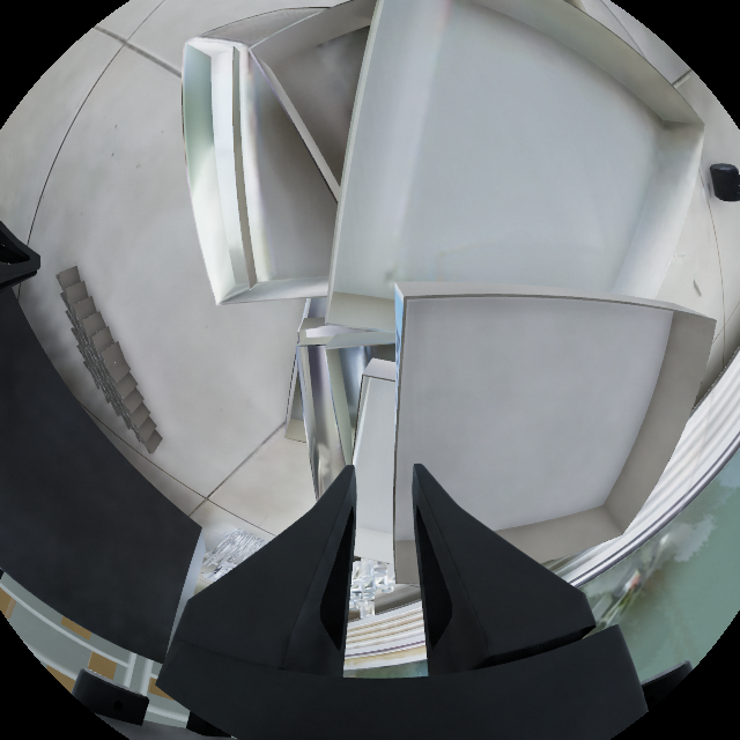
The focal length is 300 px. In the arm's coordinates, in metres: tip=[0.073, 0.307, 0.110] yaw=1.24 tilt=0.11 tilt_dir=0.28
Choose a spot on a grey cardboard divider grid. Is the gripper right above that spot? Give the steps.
Grey cardboard divider grid: pixel (137, 416)
Spot straight below the gripper: (373, 370)
Error right in the picture ≈ -0.263 m
Error up in the picture ≈ -0.080 m
Picture right, in the arm's axes = (cos(yaw), sin(yaw)) = (cos(1.24), sin(1.24)) = (0.325, 0.946)
Picture up, in the arm's axes = (-sin(yaw), cos(yaw)) = (-0.946, 0.325)
Move = error right × picture right + error up × picture up = -0.263 × (0.325, 0.946) + (-0.080) × (-0.946, 0.325) = (-0.010, -0.275) m
Goal = tip + move = (0.073, 0.307) + (-0.010, -0.275) = (0.063, 0.032) m
Length of the move = √((-0.010)² + (-0.275)²) = 0.275 m
Lined up (within 0.02 m)? 0.275 ≥ 0.02, so no
